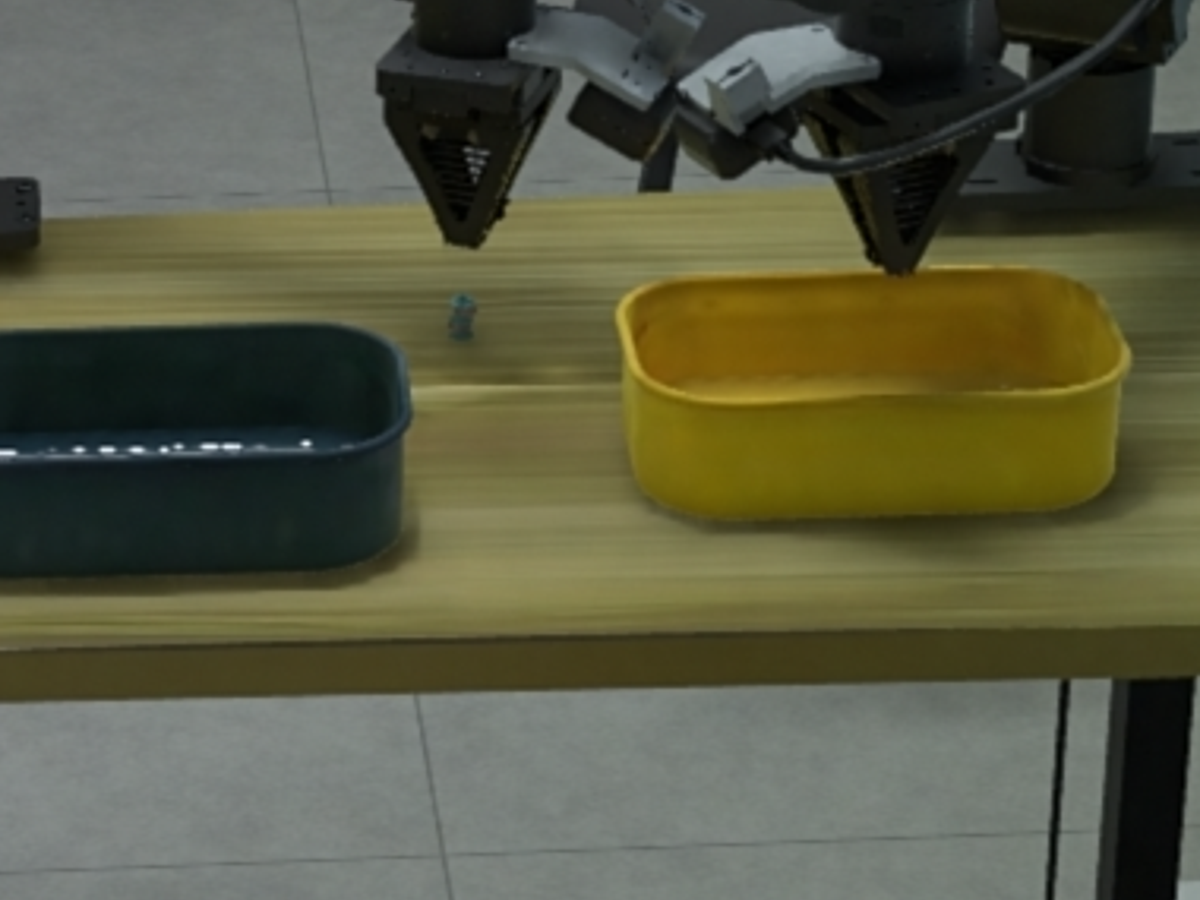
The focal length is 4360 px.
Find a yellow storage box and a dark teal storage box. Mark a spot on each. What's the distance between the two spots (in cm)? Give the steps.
Yellow storage box: at (942, 358), depth ≈ 198.8 cm
Dark teal storage box: at (317, 424), depth ≈ 196.6 cm
Offset across the image ≈ 28.8 cm
Depth offset = 198.8 - 196.6 = 2.2 cm
Distance = √(offset across the image² + depth offset²) = √(28.8² + 2.2²) = 28.9 cm
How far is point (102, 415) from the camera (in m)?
1.968
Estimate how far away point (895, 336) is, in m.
1.984
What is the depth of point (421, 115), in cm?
199.1
